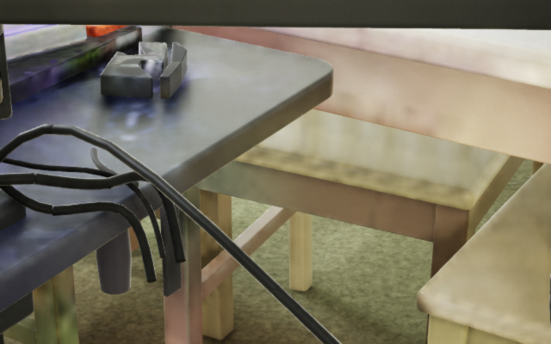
<question>pixel (468, 185) further than 3 m from cam
Answer yes or no.</question>
<answer>No.</answer>
<question>What's the camera's distance to the bracket located at (122, 70)?</question>
<answer>Approx. 0.774 m.</answer>
<question>Which is at less depth: pixel (267, 95) or pixel (410, 321)?</question>
<answer>Pixel (267, 95).</answer>
<question>Compare the depth of pixel (34, 96) and pixel (355, 123). Which is farther?</question>
<answer>Pixel (355, 123).</answer>
<question>Compare the depth of pixel (176, 174) and pixel (467, 261); which is closer to the camera?</question>
<answer>Pixel (176, 174).</answer>
